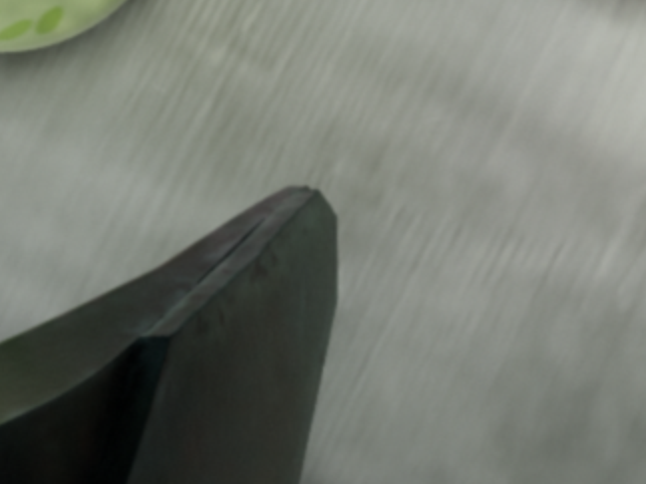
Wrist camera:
(1) Are the camera and the spot at (128,222) separated by more than 9.4 cm? Answer yes or no.
Solution: Yes.
(2) What's the range from the camera to the spot at (481,12)?
Solution: Around 21.8 cm.
(3) How far is the spot at (156,192) from where the picture was taken?
Solution: Around 23.0 cm.
(4) I want to know how far the spot at (284,96) is from the camera.
Solution: Around 22.6 cm.
